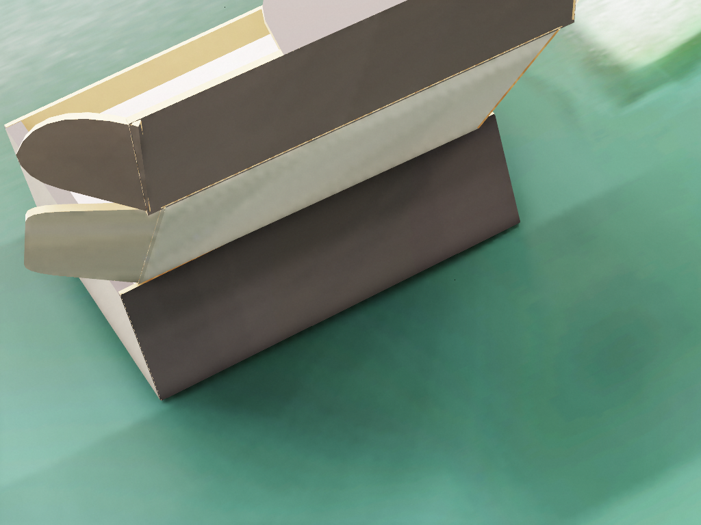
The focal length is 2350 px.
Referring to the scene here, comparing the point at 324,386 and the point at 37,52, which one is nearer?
the point at 324,386

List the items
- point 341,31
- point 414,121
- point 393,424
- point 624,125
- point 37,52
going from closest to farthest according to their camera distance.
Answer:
1. point 341,31
2. point 414,121
3. point 393,424
4. point 624,125
5. point 37,52

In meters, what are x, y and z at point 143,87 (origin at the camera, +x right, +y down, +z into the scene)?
(-0.056, -0.047, 0.634)

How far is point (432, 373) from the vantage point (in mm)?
564

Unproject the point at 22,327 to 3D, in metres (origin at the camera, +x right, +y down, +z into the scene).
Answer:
(-0.086, 0.017, 0.613)

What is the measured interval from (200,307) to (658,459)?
0.12m

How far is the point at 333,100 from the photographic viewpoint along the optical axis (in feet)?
1.54

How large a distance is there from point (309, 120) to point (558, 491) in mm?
111

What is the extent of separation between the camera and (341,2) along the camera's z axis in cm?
45.3

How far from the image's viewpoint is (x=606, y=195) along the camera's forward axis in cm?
60.0

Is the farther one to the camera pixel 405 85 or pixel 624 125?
pixel 624 125

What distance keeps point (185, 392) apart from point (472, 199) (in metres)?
0.09

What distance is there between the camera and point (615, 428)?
1.758ft

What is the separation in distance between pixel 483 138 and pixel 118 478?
0.401 ft

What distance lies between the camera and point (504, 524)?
52.1cm

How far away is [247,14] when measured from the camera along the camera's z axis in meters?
0.64

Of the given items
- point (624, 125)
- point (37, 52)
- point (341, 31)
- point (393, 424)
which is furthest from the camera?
point (37, 52)

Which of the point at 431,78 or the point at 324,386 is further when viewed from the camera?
the point at 324,386

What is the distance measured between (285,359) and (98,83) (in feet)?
0.33

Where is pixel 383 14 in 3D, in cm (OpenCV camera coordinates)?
(0.6, -4.8, 45.4)

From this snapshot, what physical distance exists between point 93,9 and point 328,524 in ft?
0.81

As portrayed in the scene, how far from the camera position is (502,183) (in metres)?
0.59

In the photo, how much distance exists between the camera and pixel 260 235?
56.5 cm
